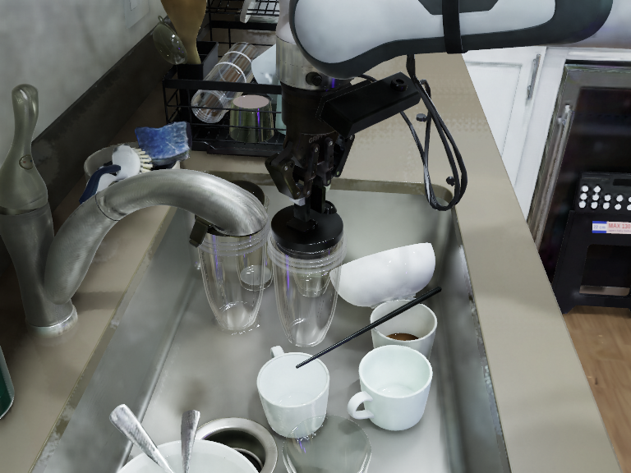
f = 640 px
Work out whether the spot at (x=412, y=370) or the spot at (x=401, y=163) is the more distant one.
spot at (x=401, y=163)

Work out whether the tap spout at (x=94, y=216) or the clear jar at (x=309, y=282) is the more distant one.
clear jar

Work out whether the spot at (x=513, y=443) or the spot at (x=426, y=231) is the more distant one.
spot at (x=426, y=231)

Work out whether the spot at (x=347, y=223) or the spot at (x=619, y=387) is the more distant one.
spot at (x=619, y=387)

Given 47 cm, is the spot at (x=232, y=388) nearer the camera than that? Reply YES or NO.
NO.

